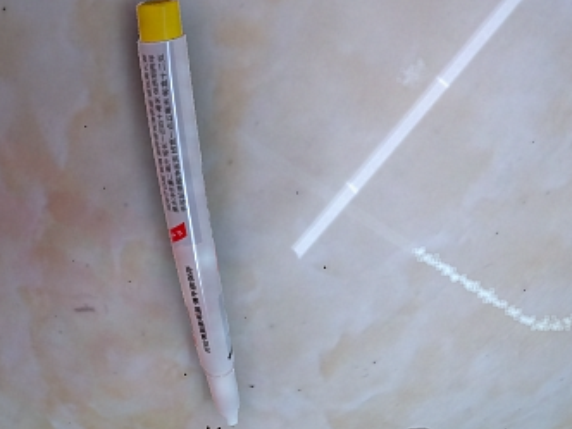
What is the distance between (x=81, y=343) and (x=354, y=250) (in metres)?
0.086

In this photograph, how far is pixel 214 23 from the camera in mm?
105

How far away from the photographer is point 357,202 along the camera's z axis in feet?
0.433

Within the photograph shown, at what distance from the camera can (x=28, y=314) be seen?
0.458 feet

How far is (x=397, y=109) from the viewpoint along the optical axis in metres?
0.120

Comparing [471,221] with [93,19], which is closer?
[93,19]

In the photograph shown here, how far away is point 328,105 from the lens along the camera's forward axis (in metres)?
0.118

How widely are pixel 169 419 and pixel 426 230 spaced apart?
10.8cm

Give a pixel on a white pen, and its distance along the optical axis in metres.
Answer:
(164, 109), 0.103 metres

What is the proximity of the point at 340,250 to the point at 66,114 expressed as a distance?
0.255 ft

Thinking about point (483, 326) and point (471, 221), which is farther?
point (483, 326)

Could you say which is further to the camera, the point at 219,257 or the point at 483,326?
the point at 483,326

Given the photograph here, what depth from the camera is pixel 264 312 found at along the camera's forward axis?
148 mm

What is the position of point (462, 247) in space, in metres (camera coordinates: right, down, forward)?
(0.051, 0.010, 0.144)

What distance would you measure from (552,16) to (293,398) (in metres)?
0.141

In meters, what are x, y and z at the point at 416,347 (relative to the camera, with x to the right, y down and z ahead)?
(0.042, 0.044, 0.164)

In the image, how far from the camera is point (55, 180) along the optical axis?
0.119 meters

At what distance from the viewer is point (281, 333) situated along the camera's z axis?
15.3cm
